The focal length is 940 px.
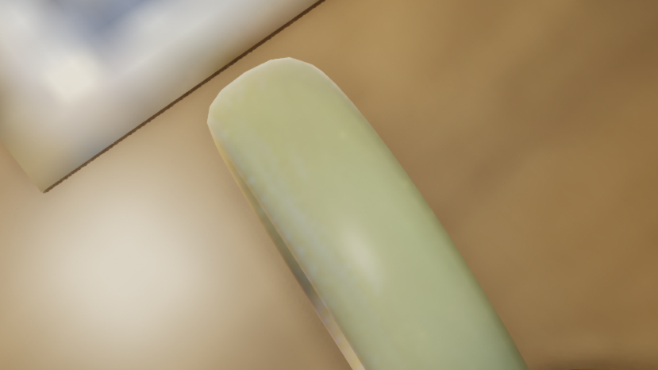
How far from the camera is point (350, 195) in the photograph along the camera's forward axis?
0.10 meters

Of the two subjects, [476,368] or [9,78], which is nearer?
[476,368]

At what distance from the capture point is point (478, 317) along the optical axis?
3.77 inches

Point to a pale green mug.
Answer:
(318, 168)

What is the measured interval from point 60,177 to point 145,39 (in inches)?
1.12

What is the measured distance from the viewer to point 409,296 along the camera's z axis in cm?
9.4

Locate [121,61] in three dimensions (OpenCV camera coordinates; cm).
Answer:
(-3.7, -2.2, 16.6)

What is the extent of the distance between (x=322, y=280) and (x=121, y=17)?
0.292ft

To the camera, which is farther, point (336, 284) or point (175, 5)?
point (175, 5)

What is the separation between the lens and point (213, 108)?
0.372 feet

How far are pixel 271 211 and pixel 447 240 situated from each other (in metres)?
0.02

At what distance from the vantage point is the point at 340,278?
9.5cm

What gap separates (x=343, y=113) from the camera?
3.99 inches

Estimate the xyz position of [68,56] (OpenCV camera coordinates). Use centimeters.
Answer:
(-4.6, -2.3, 16.6)

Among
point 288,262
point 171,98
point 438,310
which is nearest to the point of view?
point 438,310

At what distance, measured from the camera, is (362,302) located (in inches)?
3.72

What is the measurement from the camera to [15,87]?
165 mm
